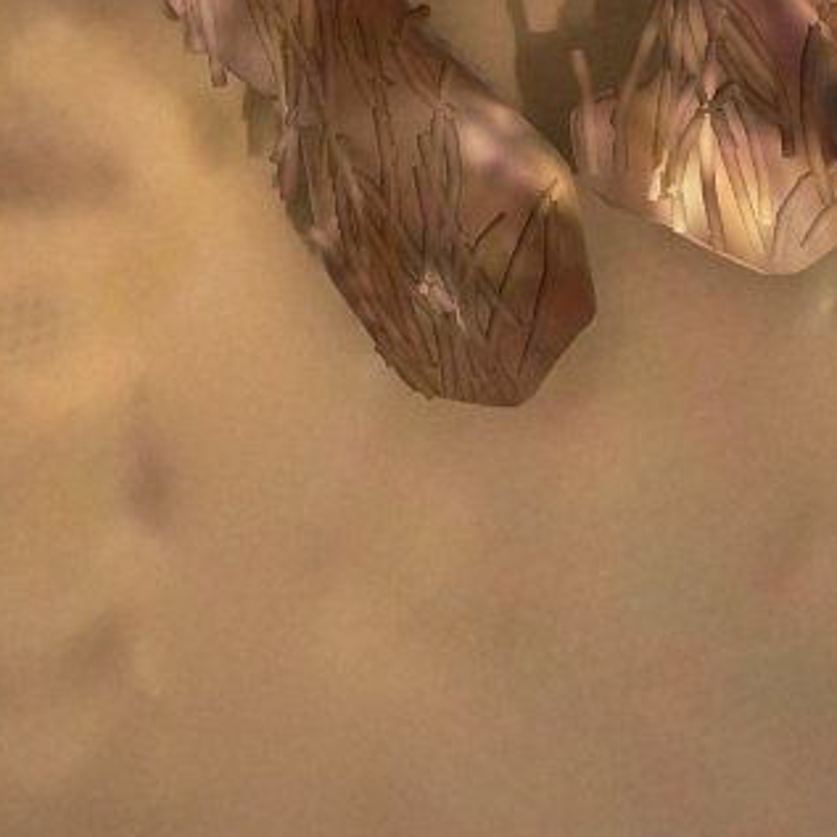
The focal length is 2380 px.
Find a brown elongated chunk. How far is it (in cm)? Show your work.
Position in the image: (444, 186)
Edge pixels: (281, 200), (478, 79)
Apparent size = sqrt((478 - 281)^2 + (200 - 79)^2) = 231 px
Physical size ≈ 1.7 cm
Distance from the camera = focal length * physical size / apparent size = 2380 * 1.7 / 231 = 17.5 cm
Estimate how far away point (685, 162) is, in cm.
17.6
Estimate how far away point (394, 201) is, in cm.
17.2
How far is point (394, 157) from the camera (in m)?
0.171
